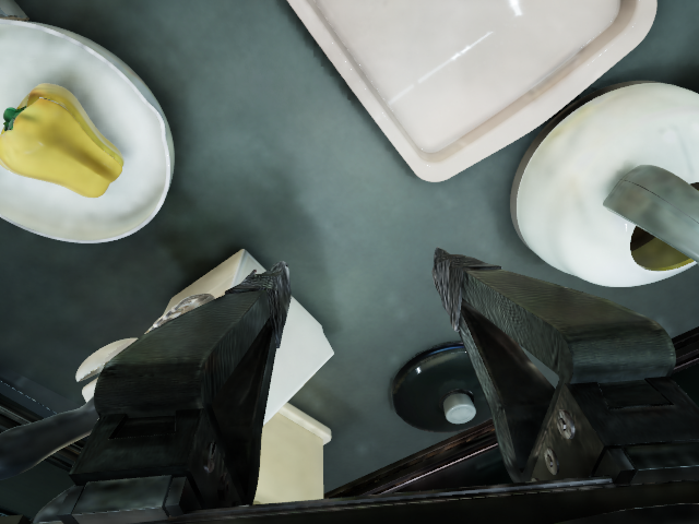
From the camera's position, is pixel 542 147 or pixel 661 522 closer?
pixel 661 522

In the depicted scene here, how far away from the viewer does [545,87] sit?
0.739ft

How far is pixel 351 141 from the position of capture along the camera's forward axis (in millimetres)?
243

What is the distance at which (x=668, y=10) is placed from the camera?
0.216 meters

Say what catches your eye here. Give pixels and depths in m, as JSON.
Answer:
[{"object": "white kettle", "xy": [590, 159], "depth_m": 0.211}, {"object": "yellow bell pepper", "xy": [83, 153], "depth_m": 0.205}]

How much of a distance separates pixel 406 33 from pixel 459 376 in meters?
0.263

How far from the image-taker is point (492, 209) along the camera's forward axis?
0.274 meters

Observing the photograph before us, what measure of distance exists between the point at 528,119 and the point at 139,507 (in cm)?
24.9

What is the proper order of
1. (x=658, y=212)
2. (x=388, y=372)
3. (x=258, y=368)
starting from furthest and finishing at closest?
(x=388, y=372) → (x=658, y=212) → (x=258, y=368)

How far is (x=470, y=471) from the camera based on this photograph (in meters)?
0.410

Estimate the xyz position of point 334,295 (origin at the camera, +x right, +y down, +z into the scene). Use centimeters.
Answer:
(-1.1, 2.6, 30.6)

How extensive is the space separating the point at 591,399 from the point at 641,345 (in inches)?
0.56

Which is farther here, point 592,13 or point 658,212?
point 592,13

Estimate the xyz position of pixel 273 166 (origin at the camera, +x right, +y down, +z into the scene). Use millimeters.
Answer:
(-48, -60, 249)

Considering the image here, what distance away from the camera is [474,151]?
0.782 feet

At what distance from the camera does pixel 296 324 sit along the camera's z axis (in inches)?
10.94

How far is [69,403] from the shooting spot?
35.4 cm

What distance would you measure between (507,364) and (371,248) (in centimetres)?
17.8
